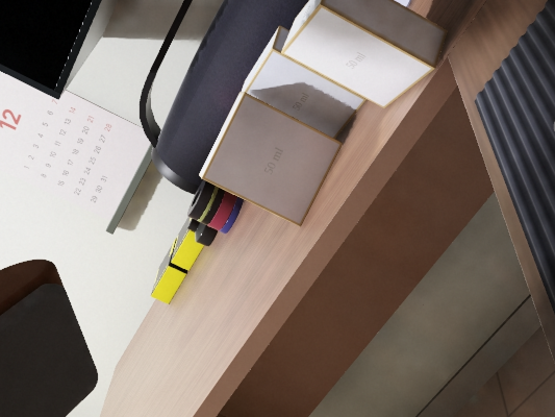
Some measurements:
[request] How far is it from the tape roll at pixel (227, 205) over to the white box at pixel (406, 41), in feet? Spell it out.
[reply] Two feet.
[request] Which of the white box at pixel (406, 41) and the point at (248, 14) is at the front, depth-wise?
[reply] The white box at pixel (406, 41).
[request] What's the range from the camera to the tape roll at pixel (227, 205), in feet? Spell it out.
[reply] Four feet.
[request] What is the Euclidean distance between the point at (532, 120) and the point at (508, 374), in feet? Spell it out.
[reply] Five feet.
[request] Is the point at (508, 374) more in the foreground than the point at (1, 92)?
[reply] No.
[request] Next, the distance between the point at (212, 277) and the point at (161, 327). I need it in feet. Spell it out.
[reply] One foot.
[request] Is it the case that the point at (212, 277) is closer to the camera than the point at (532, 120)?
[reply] No.
